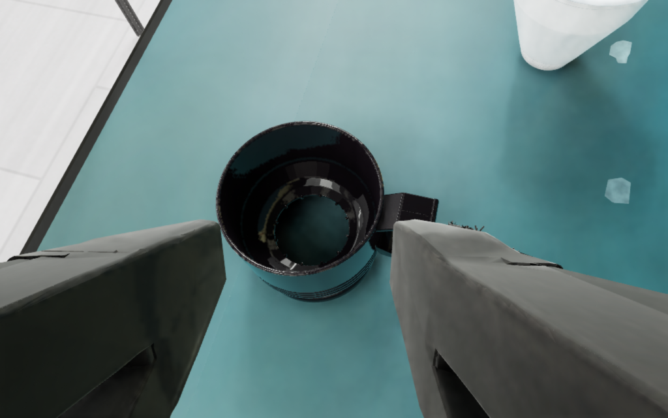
<question>Which lies at a shorter distance from the camera: the black container at (352, 175) or pixel (338, 70)?</question>
<answer>the black container at (352, 175)</answer>
<question>how far apart the black container at (352, 175) and pixel (593, 100)</question>
<answer>~161 mm</answer>
<question>Depth reading at pixel (109, 83)?</question>
<answer>~1268 mm</answer>
